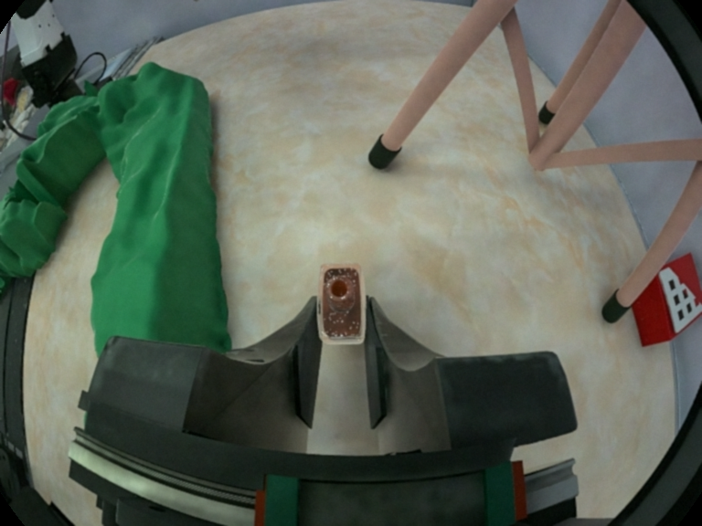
Q: What's the depth of the green cloth @ 166,160 in this frame?
A: 7.4 inches
Q: the small bottle @ 338,282 vs pixel 398,299, which is further away
A: pixel 398,299
Q: How far back from the lens is pixel 134,223?
A: 6.2 inches
Q: Find the depth of the pink music stand @ 580,90.
A: 4.6 inches
